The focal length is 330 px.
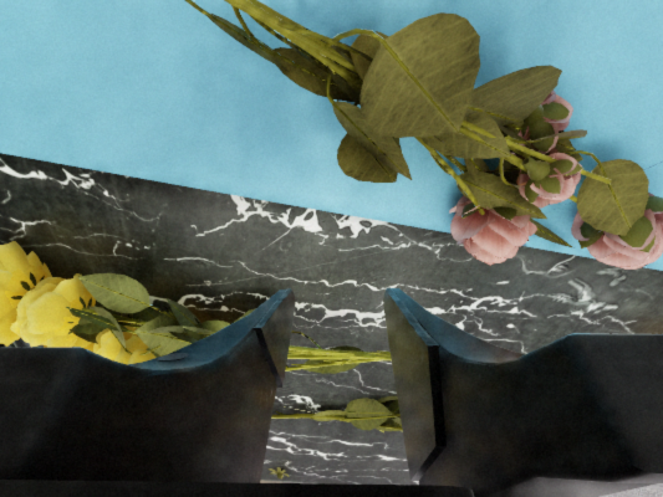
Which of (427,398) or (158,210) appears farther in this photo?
(158,210)

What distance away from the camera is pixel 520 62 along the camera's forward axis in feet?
0.583

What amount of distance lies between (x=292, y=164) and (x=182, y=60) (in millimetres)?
81

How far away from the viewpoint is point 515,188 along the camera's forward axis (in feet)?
0.616

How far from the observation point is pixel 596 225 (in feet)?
0.636

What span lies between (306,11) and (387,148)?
0.280 ft

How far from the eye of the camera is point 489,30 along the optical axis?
16.9 centimetres

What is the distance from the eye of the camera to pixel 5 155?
0.221 metres

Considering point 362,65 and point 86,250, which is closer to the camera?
point 362,65

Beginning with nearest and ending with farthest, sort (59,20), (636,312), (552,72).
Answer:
(552,72), (59,20), (636,312)

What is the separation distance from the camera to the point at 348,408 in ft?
1.284

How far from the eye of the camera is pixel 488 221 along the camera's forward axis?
0.197 m

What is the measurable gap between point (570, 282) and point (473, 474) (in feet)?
0.925

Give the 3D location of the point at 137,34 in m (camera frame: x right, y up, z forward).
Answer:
(-0.101, 0.112, 0.173)

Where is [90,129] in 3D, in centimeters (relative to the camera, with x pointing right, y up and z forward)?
(-14.7, 7.2, 20.3)

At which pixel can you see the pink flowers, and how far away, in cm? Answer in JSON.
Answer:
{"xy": [526, 108], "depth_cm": 15.5}

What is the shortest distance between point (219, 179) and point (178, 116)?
4.3 cm

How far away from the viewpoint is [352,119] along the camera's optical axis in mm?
147
